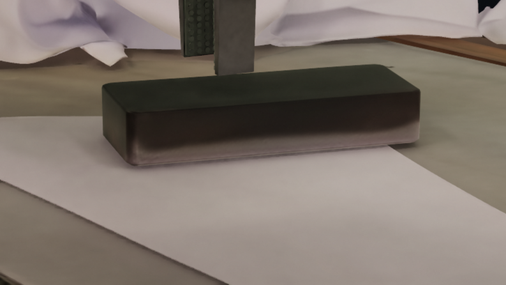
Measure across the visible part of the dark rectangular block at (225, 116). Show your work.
Actual span: about 19.0 cm
Opposite edges: (102, 125), (420, 103)
Span in the image = sqrt((420 - 102)^2 + (125 - 103)^2) = 319 px
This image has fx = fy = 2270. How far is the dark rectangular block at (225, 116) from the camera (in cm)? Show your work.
Depth = focal length * actual span / span in the image = 2270 * 19.0 / 319 = 135.2 cm
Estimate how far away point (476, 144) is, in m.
1.380
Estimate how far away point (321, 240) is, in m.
1.191
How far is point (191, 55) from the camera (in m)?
1.382
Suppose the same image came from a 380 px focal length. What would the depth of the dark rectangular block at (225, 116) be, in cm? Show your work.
Depth = focal length * actual span / span in the image = 380 * 19.0 / 319 = 22.6 cm
